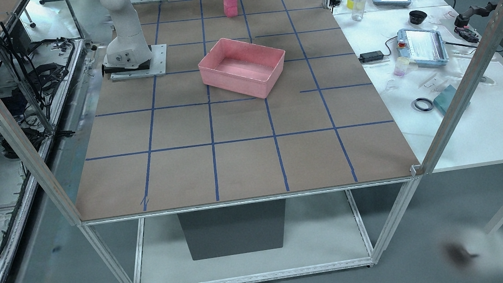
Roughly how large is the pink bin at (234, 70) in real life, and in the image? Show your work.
Actual span ≈ 34.7 cm
Edges: (201, 60), (279, 75)
Apparent span = sqrt((279 - 201)^2 + (75 - 60)^2) = 79 px
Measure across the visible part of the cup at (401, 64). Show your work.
Actual span ≈ 9.4 cm
Edges: (398, 76), (404, 57)
Apparent span = sqrt((404 - 398)^2 + (76 - 57)^2) = 20 px
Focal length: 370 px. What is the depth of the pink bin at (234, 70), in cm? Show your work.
Distance from the camera = focal length * actual span / apparent span = 370 * 34.7 / 79 = 162.5 cm
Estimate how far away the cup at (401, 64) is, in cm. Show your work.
Distance from the camera = focal length * actual span / apparent span = 370 * 9.4 / 20 = 173.9 cm
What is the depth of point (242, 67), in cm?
171.3
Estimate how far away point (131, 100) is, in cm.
158.7
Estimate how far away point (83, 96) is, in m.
2.935
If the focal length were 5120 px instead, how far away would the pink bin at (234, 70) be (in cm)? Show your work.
Distance from the camera = focal length * actual span / apparent span = 5120 * 34.7 / 79 = 2248.9 cm
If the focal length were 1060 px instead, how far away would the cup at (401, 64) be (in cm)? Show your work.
Distance from the camera = focal length * actual span / apparent span = 1060 * 9.4 / 20 = 498.2 cm
